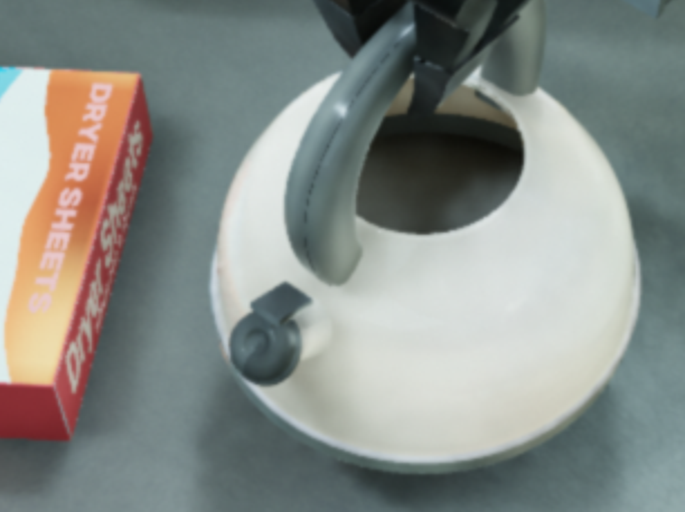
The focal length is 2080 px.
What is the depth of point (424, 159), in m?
0.64
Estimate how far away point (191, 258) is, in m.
0.67
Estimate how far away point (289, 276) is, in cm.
55.6
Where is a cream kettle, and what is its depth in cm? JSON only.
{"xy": [330, 240], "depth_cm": 52.5}
